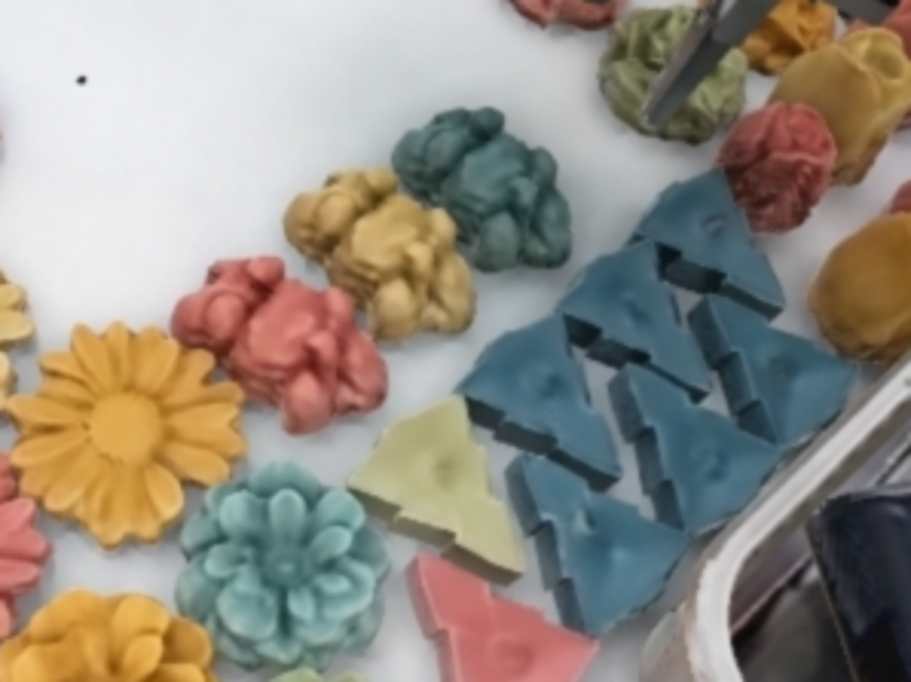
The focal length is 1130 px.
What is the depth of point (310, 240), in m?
0.312
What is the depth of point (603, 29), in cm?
37.8
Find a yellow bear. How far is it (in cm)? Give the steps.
Position in the image: (402, 258)
Edge pixels: (327, 180), (459, 333)
Apparent size = sqrt((459 - 327)^2 + (333 - 180)^2) = 202 px
Real size: about 5.7 cm
Distance from the camera = focal length * real size / apparent size = 1130 * 5.7 / 202 = 31.9 cm
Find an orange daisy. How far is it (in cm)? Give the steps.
Position in the image: (108, 402)
Edge pixels: (67, 519), (179, 343)
Apparent size = sqrt((179 - 67)^2 + (519 - 343)^2) = 209 px
Real size: about 5.1 cm
Distance from the camera = focal length * real size / apparent size = 1130 * 5.1 / 209 = 27.6 cm
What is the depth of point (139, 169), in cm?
32.1
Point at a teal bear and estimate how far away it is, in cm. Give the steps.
Position in the image: (512, 209)
Edge pixels: (434, 118), (560, 265)
Apparent size = sqrt((560 - 434)^2 + (265 - 118)^2) = 194 px
Real size: about 5.8 cm
Distance from the camera = focal length * real size / apparent size = 1130 * 5.8 / 194 = 33.8 cm
